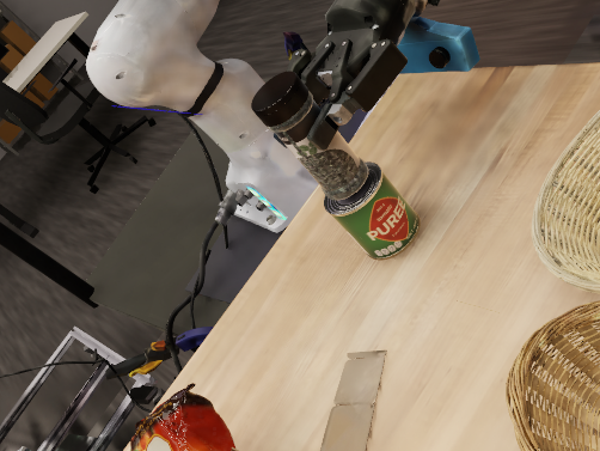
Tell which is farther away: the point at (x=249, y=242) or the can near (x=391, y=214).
The point at (x=249, y=242).

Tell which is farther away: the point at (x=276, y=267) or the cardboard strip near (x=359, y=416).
The point at (x=276, y=267).

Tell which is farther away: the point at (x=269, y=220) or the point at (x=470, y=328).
The point at (x=269, y=220).

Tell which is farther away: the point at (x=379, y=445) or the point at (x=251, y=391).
The point at (x=251, y=391).

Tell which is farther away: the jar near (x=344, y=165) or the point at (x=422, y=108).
The point at (x=422, y=108).

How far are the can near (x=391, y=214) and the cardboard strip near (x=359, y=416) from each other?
Approx. 0.193 m.

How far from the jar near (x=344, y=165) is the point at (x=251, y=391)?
Approx. 0.248 m.

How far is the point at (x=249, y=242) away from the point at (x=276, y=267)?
Approx. 0.280 m.

